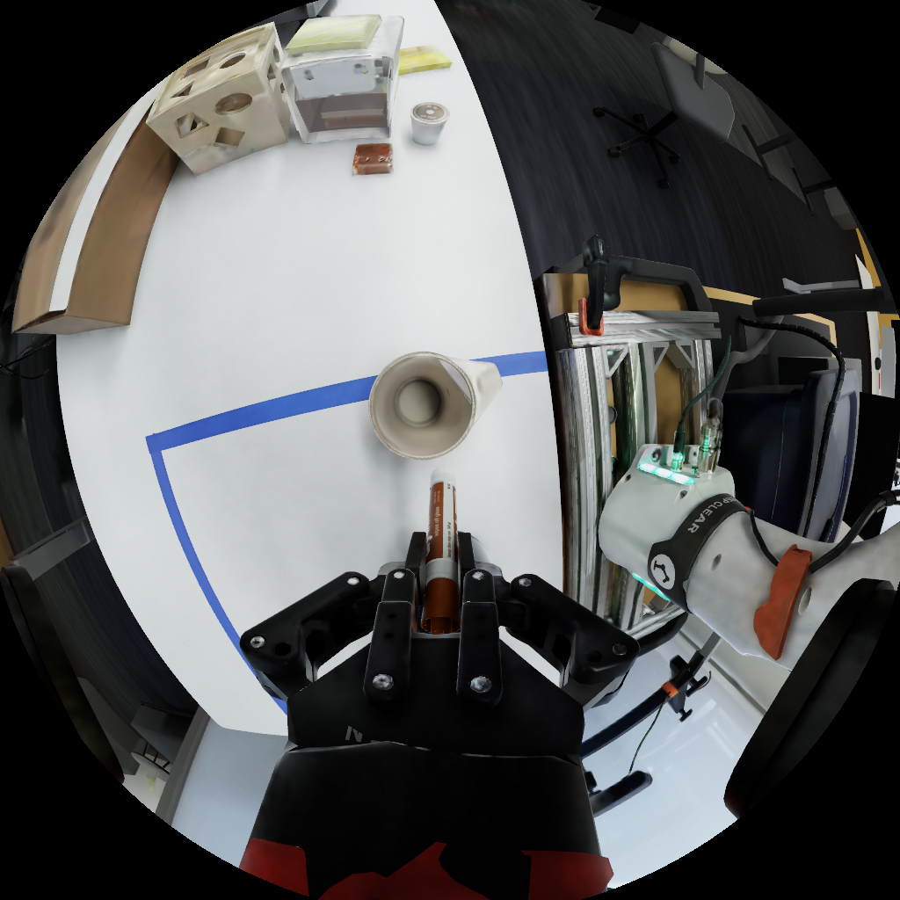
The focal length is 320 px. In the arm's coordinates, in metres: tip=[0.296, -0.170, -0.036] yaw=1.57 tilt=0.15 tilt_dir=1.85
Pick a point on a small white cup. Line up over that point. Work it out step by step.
Small white cup: pixel (424, 131)
Spot straight below the gripper: (437, 528)
Gap right in the picture ≈ -0.002 m
Gap up in the picture ≈ 0.402 m
Picture right, in the arm's axes = (cos(yaw), sin(yaw)) = (cos(1.57), sin(1.57)) = (0.001, 1.000)
Picture up, in the arm's axes = (-sin(yaw), cos(yaw)) = (-1.000, 0.001)
Move = gap right × picture right + gap up × picture up = -0.002 × (0.001, 1.000) + 0.402 × (-1.000, 0.001) = (-0.402, -0.002) m
Target = tip + move = (0.296, -0.170) + (-0.402, -0.002) = (-0.106, -0.172) m
Distance to move = √((-0.402)² + (-0.002)²) = 0.402 m
Already lined up (within 0.02 m)? 0.402 ≥ 0.02, so no
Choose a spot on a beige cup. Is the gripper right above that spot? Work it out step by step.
Beige cup: pixel (431, 396)
Spot straight below the gripper: (437, 528)
Gap right in the picture ≈ 0.011 m
Gap up in the picture ≈ 0.075 m
Picture right, in the arm's axes = (cos(yaw), sin(yaw)) = (cos(1.57), sin(1.57)) = (0.001, 1.000)
Picture up, in the arm's axes = (-sin(yaw), cos(yaw)) = (-1.000, 0.001)
Move = gap right × picture right + gap up × picture up = 0.011 × (0.001, 1.000) + 0.075 × (-1.000, 0.001) = (-0.075, 0.011) m
Target = tip + move = (0.296, -0.170) + (-0.075, 0.011) = (0.221, -0.159) m
Distance to move = √((-0.075)² + 0.011²) = 0.076 m
Lined up (within 0.02 m)? 0.076 ≥ 0.02, so no
